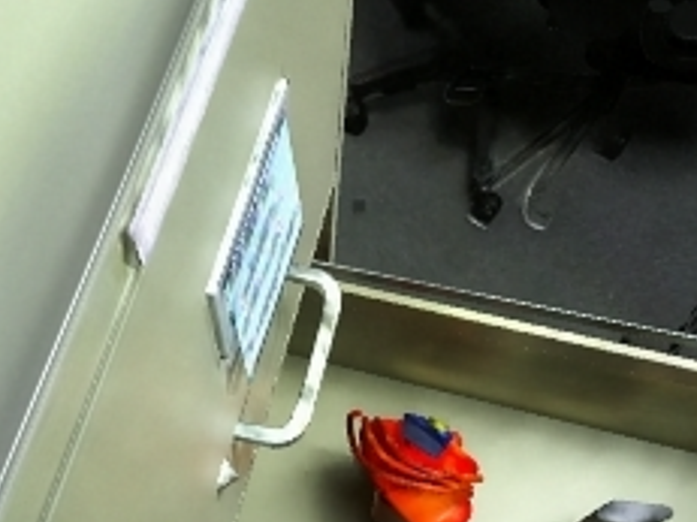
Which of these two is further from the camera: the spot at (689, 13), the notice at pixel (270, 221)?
The spot at (689, 13) is the more distant one.
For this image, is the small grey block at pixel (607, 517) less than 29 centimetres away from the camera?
No.
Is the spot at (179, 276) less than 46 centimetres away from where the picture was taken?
Yes.
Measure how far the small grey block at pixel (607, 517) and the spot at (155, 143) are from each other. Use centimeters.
About 59.9 centimetres, straight-line.
